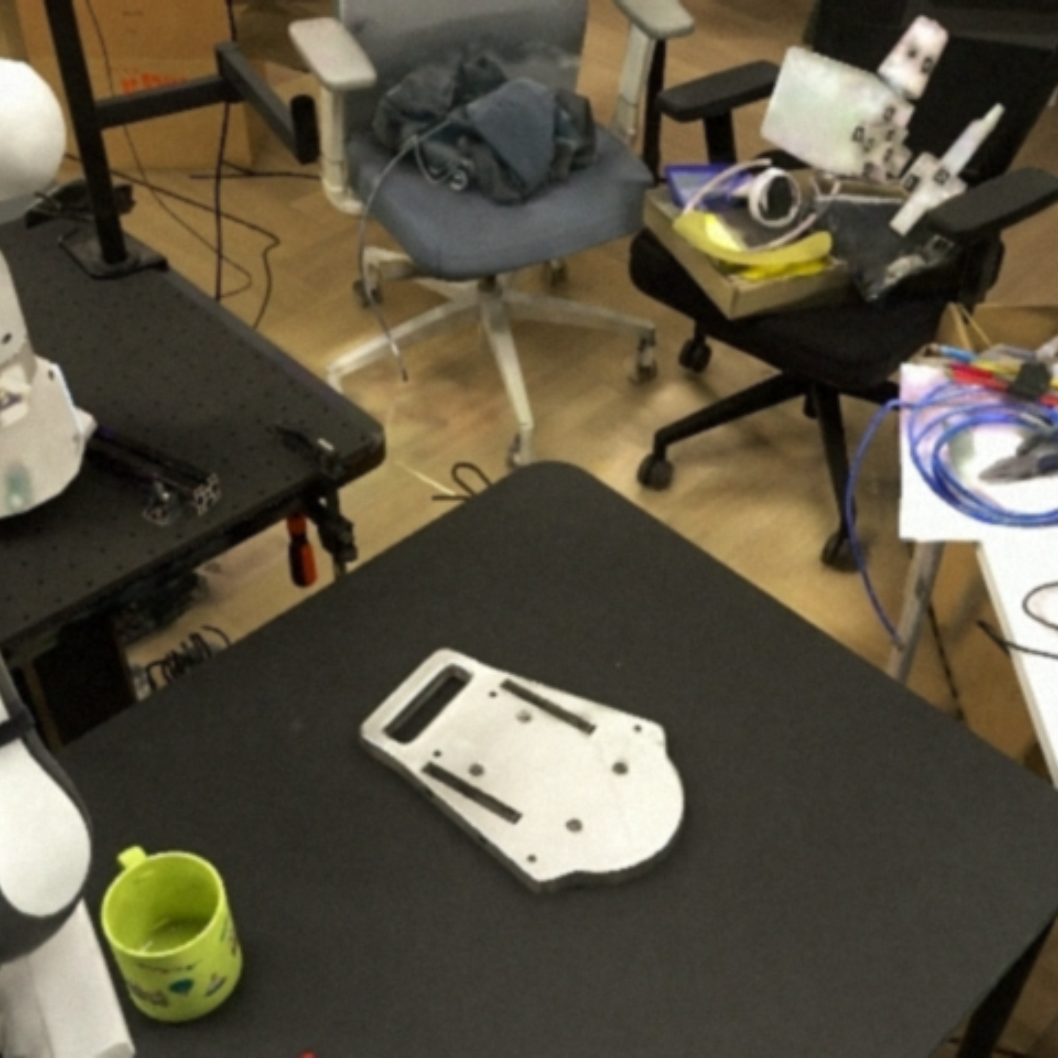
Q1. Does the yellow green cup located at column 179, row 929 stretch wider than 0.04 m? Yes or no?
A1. Yes

